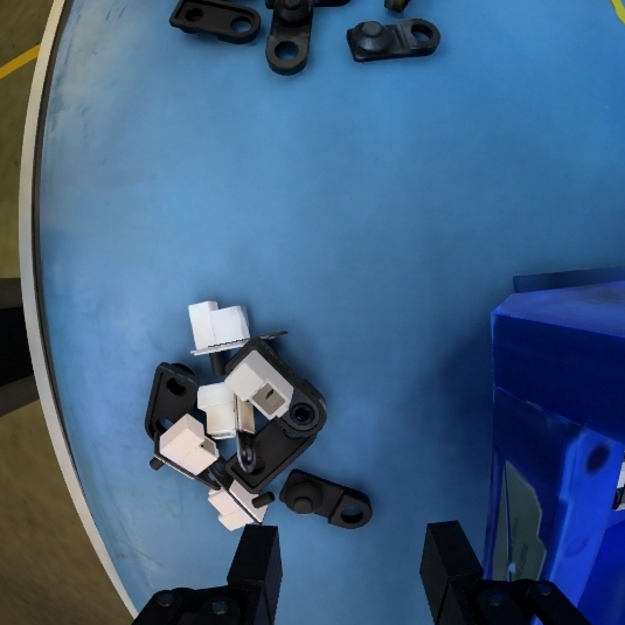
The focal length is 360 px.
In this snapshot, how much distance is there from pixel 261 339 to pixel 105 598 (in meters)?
1.964

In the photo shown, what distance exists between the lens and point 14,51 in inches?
36.56

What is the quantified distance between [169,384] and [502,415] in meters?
0.136

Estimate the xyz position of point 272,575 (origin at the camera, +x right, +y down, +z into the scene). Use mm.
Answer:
(-10, 58, 66)

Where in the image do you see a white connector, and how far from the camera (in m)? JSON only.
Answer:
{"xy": [279, 388], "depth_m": 0.131}

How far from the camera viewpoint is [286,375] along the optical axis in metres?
0.143

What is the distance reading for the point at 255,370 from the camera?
125 mm

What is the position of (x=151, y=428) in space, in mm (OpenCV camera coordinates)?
(-79, 56, 160)

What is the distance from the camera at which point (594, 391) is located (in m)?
0.058

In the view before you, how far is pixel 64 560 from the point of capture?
1152mm

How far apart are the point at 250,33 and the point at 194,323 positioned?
141 millimetres

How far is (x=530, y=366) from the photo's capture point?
3.17 inches

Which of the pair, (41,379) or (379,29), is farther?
(41,379)

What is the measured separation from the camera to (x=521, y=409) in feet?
0.275

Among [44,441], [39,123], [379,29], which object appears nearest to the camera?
[379,29]

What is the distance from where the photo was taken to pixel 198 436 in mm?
145

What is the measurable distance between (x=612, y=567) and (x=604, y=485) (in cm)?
17.9

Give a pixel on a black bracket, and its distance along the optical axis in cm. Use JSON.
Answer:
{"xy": [321, 501], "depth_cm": 15.9}

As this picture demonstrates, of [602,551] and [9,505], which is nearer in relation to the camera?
[602,551]
